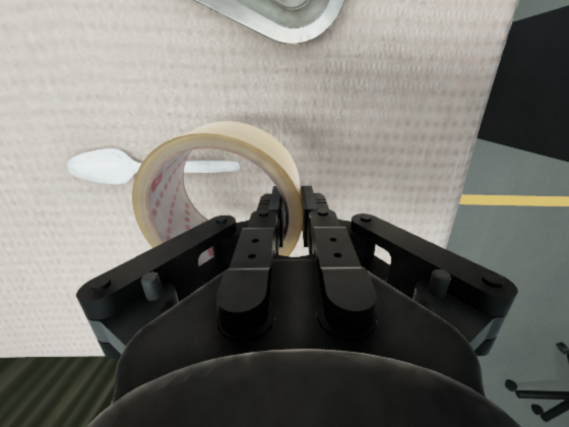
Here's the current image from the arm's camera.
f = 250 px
- the white plastic spoon at (x=100, y=161) distance to camera: 22.1 cm.
- farther from viewpoint the spot at (x=552, y=12) vs the spot at (x=392, y=301): The spot at (x=552, y=12).
- the spot at (x=322, y=7) camera depth: 16.1 cm.
- depth order the spot at (x=471, y=305) vs the spot at (x=309, y=237) - farther: The spot at (x=309, y=237).
- distance from camera to the spot at (x=401, y=299): 7.0 cm.
